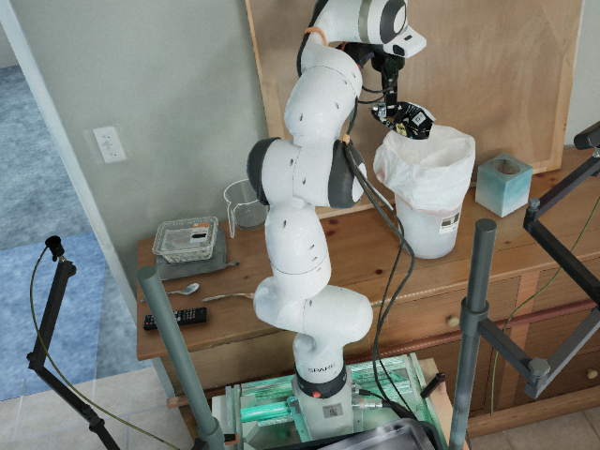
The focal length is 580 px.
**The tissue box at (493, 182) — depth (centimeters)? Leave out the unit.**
170

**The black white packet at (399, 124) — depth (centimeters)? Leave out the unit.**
144

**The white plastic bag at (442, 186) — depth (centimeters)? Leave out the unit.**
142

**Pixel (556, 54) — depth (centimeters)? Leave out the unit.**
165

